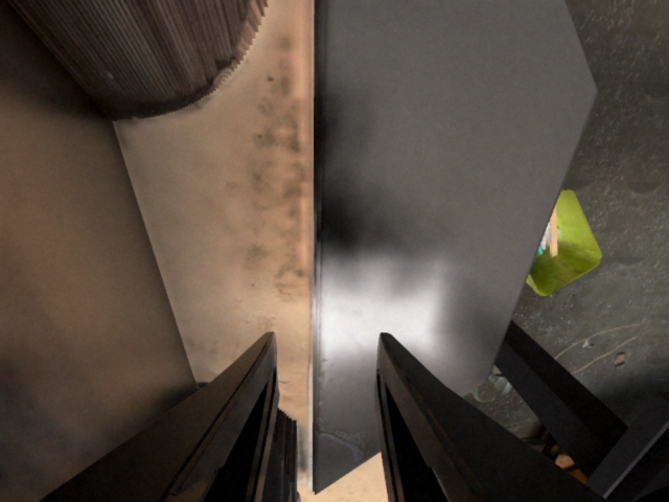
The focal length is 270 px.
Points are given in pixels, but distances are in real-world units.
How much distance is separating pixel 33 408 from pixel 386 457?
0.09 m

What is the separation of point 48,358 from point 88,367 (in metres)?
0.01

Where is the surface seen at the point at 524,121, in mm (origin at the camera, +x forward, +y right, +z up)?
(91, 64, 44)

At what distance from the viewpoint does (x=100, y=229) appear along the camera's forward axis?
0.254 feet

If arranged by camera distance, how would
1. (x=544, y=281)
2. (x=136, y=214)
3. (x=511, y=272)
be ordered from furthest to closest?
(x=544, y=281) > (x=511, y=272) > (x=136, y=214)

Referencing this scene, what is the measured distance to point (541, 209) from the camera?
0.10 m

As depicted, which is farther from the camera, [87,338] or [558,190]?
[558,190]

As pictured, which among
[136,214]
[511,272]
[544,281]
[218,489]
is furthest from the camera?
[544,281]

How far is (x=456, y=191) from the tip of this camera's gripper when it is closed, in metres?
0.07

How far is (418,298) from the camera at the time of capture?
11.7 centimetres

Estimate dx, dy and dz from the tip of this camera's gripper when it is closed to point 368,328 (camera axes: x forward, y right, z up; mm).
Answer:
(24, 19, 0)

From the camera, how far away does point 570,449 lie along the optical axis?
261 mm

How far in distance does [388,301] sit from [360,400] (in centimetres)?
6.2

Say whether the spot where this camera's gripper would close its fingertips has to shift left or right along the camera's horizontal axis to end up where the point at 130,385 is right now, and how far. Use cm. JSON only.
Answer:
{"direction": "left", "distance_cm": 6.3}

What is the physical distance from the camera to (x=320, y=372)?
129 millimetres

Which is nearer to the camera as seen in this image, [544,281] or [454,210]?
[454,210]

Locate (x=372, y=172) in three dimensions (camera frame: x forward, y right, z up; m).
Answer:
(0.092, 0.013, 0.027)

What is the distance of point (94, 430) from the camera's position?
7.3cm

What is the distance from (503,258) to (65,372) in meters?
0.15

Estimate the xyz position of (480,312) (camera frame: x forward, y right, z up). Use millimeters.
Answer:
(124, 68, -28)

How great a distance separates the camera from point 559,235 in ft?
2.20

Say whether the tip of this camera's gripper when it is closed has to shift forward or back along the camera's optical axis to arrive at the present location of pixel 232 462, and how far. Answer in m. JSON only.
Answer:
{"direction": "back", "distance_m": 0.024}

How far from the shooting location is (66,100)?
68 mm

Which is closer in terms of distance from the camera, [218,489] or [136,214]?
[218,489]

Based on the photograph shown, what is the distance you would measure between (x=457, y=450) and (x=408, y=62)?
3.78 inches

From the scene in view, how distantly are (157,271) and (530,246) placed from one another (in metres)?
0.15

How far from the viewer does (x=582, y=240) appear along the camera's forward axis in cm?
61.2
